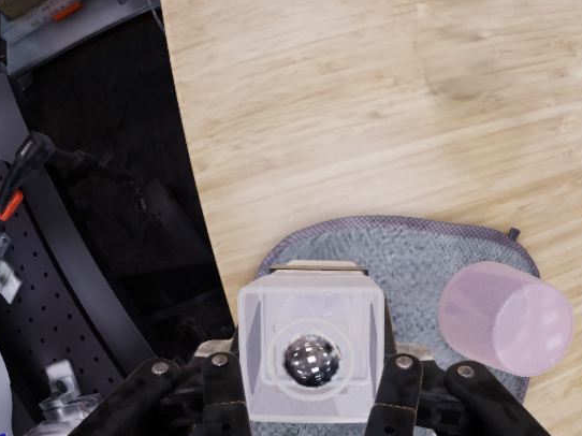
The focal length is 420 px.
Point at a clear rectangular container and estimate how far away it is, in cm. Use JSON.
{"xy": [329, 358], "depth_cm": 11.4}
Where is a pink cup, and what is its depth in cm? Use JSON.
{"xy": [527, 308], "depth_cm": 21.2}
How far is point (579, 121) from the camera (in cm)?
30.5
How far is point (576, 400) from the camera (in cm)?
29.4
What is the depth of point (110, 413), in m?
0.095
